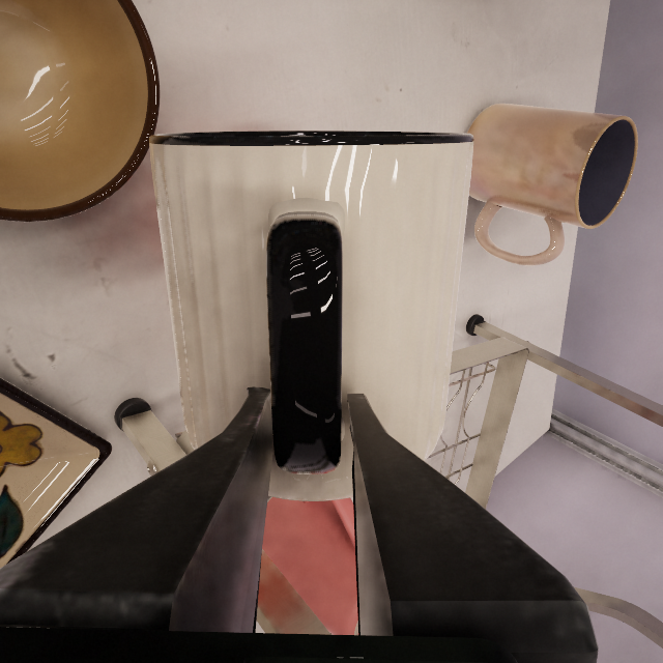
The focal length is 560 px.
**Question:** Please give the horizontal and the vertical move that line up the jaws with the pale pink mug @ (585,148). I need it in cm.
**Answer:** Right 19.3 cm, then up 10.5 cm.

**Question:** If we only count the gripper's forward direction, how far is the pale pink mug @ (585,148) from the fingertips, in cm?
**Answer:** 30.0 cm.

